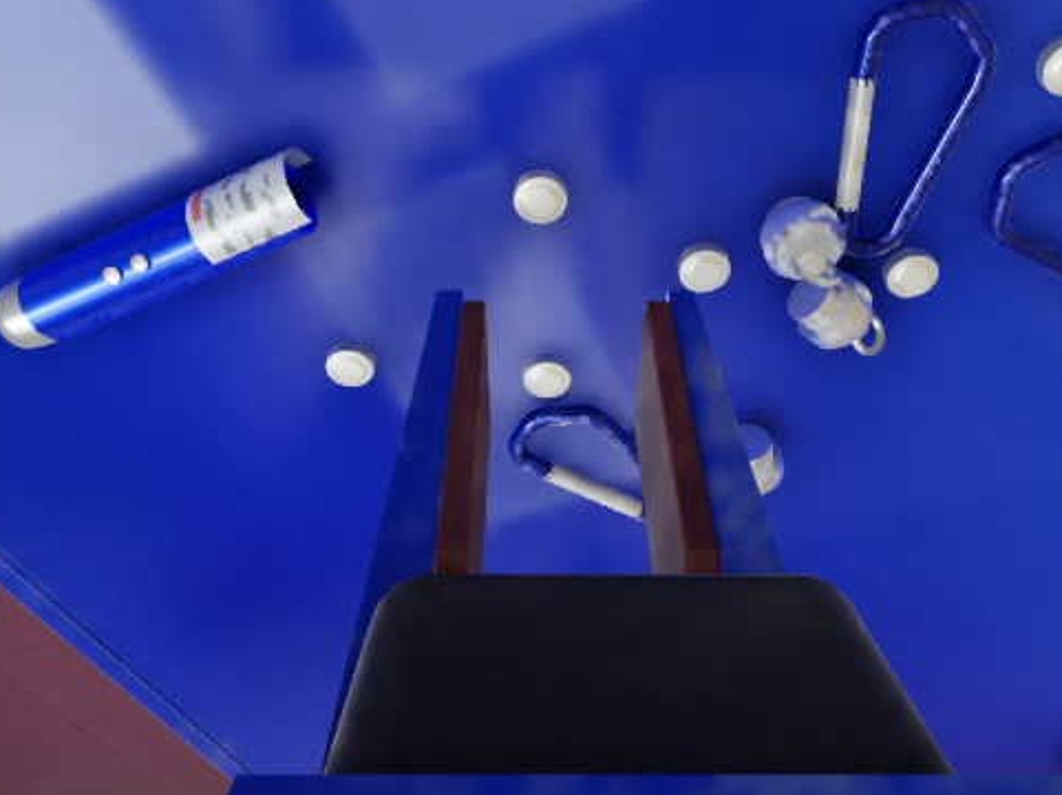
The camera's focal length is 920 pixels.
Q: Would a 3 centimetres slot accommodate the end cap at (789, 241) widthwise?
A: Yes
